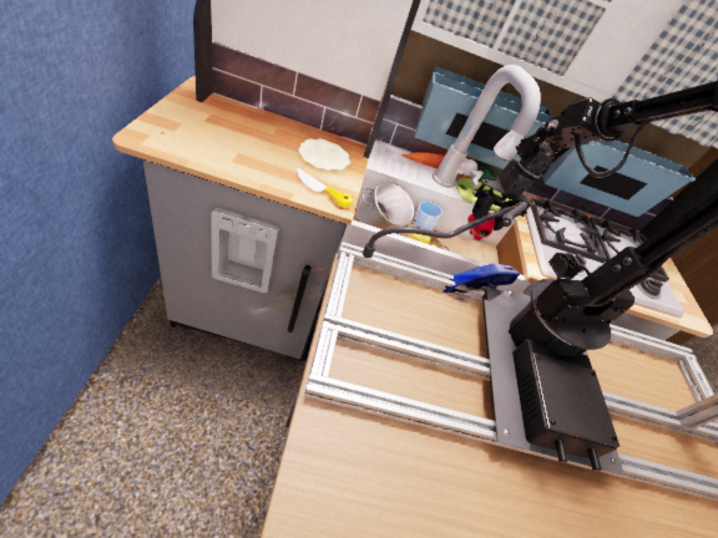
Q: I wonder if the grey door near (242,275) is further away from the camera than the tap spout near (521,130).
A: Yes.
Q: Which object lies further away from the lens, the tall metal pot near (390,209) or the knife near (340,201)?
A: tall metal pot
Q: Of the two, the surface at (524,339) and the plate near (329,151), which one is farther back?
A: plate near (329,151)
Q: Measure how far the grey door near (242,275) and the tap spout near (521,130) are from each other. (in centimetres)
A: 57.8
